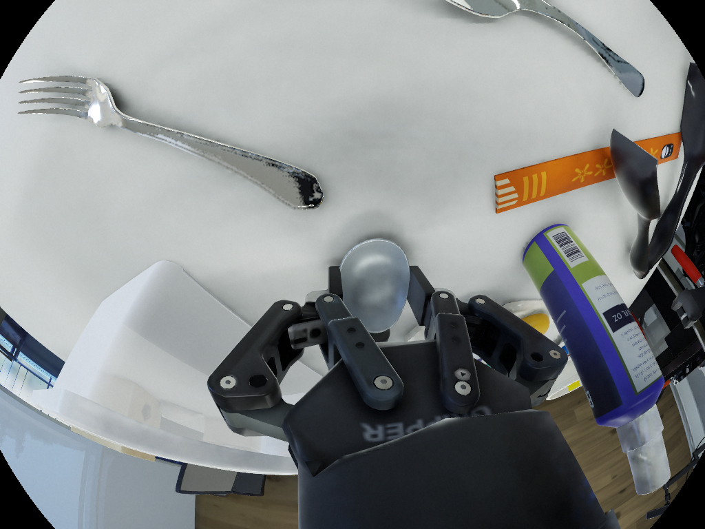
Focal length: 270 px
Compare the silver spoon at (493, 9) with the spot at (189, 155): which one is closer to the camera?
The silver spoon at (493, 9).

The spot at (491, 86) — depth?
Approximately 9.9 cm.

What's the depth of the silver utensil at (269, 173) in this frame?
Approximately 12.6 cm.

Along the viewing direction, how far away is the spray bottle at (593, 337)?
Approximately 11.0 cm.

From where this photo was taken, how far away is the spot at (506, 136)?
Approximately 11.8 cm.

